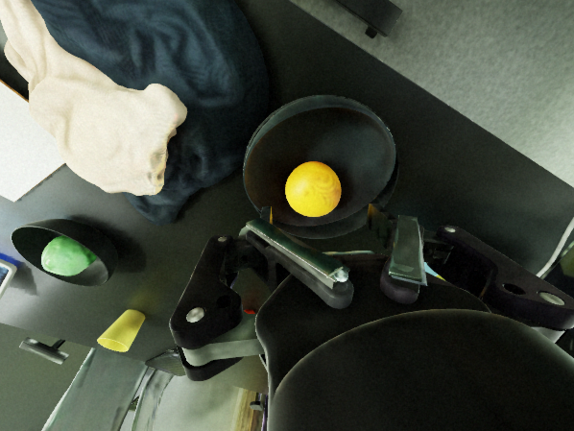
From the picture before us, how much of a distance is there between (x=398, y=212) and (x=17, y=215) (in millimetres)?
711

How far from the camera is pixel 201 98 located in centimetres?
17.6

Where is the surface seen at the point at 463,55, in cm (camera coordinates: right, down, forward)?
(66.1, -60.3, 71.3)

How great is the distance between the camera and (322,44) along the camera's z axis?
194mm

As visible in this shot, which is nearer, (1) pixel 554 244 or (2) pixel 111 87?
(2) pixel 111 87

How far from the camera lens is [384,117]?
22.7cm

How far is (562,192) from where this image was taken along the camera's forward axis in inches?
10.17

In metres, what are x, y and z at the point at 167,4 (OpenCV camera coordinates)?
(-0.093, -0.165, 0.148)

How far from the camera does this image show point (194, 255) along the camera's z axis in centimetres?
40.7

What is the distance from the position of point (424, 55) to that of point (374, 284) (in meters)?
1.030

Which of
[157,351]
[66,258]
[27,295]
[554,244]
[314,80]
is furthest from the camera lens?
[157,351]

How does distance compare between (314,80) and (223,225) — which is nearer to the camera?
(314,80)

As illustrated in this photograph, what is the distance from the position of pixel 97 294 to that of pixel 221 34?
0.702m

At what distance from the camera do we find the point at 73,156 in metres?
0.182

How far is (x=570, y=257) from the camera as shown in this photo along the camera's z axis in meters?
0.293

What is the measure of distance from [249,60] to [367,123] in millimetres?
128

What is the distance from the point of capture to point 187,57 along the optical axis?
159mm
